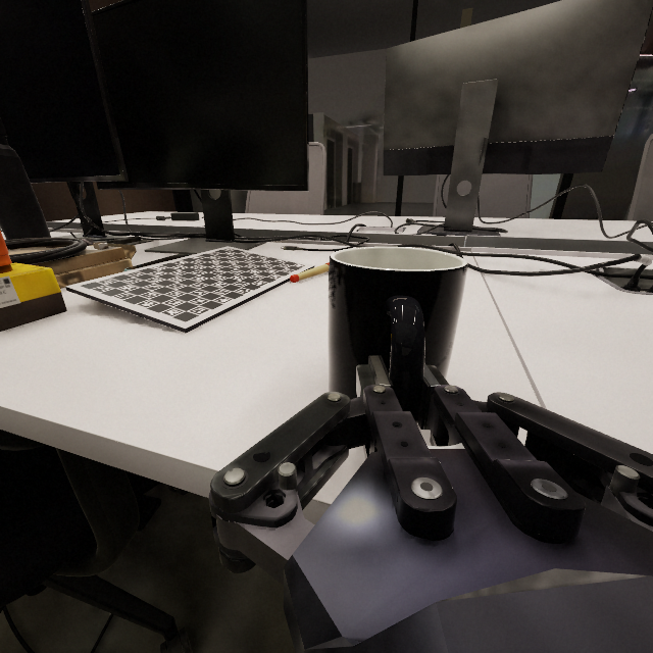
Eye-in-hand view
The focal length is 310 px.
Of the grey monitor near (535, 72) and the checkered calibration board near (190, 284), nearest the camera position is the checkered calibration board.
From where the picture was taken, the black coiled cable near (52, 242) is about 54.5 centimetres away.
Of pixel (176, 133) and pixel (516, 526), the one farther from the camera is pixel (176, 133).
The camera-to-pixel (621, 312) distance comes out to 36.7 centimetres.
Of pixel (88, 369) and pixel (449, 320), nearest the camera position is pixel (449, 320).
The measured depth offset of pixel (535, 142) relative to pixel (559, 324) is 47.5 centimetres.
